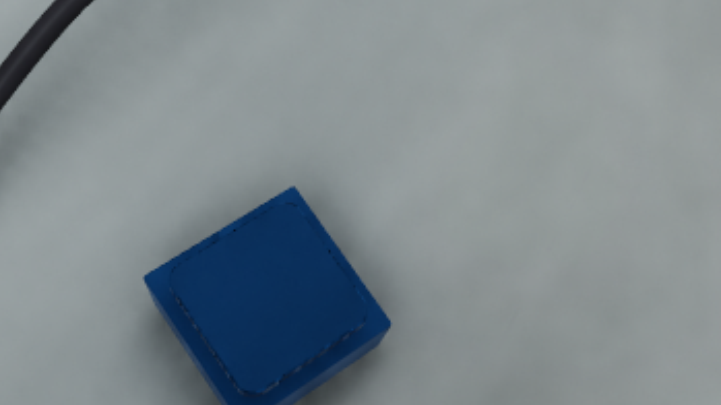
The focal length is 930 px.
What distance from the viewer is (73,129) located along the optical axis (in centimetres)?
19.3

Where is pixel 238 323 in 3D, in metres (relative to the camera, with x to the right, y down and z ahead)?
(-0.021, 0.021, 0.159)

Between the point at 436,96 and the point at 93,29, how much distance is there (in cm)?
7.4

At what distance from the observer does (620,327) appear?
7.52 inches

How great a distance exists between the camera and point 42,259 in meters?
0.184

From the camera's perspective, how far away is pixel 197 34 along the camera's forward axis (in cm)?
20.3

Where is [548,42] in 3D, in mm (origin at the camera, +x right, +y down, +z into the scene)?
(43, -36, 212)

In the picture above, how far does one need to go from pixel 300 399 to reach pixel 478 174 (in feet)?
0.200

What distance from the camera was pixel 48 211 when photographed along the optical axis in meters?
0.187

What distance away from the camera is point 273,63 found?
20.3cm

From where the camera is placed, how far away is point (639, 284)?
0.195 metres

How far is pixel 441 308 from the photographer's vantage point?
0.188 metres
